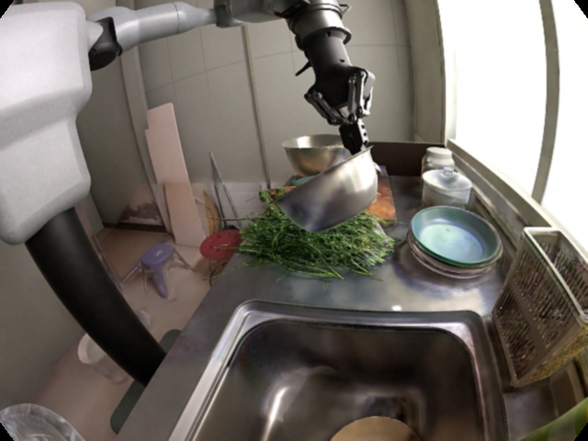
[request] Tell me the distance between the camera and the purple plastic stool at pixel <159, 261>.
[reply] The camera is 1.433 metres from the purple plastic stool at pixel <159, 261>.
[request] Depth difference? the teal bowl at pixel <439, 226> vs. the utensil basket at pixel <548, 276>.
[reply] Roughly 0.320 metres farther from the camera.
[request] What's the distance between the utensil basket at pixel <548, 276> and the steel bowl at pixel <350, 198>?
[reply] I get 0.262 metres.
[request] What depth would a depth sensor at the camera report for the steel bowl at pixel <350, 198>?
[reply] The camera is 0.283 metres from the steel bowl at pixel <350, 198>.
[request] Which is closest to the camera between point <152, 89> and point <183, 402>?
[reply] Should be point <183, 402>.
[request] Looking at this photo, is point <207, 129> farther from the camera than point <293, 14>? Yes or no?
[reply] Yes.
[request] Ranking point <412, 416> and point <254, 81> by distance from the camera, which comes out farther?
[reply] Looks like point <254, 81>.
